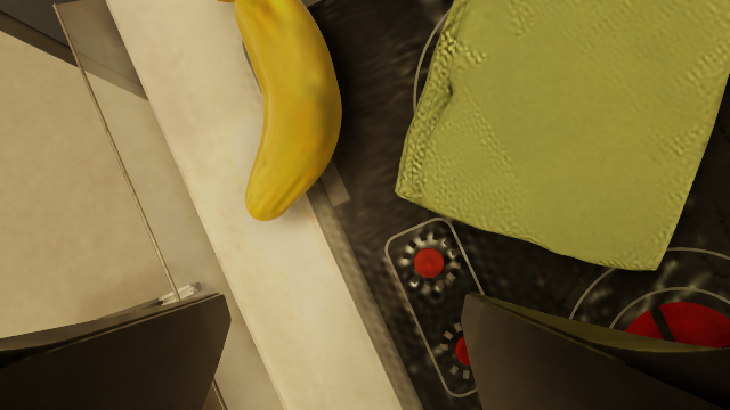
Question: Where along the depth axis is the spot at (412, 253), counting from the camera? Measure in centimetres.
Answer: 17 centimetres

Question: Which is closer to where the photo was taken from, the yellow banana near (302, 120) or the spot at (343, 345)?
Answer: the yellow banana near (302, 120)

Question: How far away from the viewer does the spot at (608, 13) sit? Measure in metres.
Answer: 0.17 metres

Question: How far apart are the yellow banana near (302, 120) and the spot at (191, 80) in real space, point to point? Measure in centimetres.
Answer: 7 centimetres

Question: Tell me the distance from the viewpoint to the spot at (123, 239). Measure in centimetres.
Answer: 89 centimetres

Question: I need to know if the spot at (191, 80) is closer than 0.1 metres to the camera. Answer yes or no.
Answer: no

